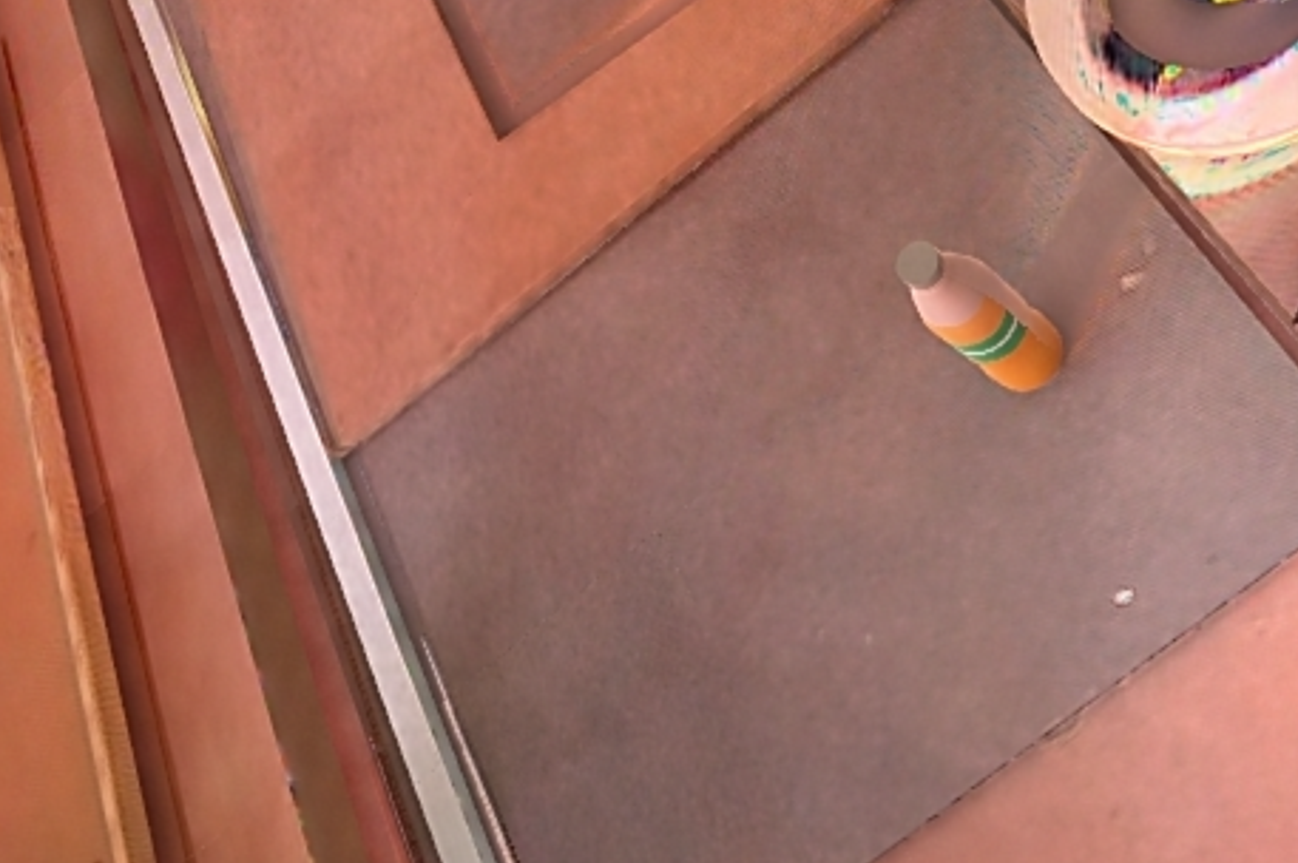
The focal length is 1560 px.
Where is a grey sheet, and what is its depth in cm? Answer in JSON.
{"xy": [674, 506], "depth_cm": 120.2}
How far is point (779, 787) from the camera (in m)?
1.08
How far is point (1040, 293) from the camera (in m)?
1.12
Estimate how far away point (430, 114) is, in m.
1.45
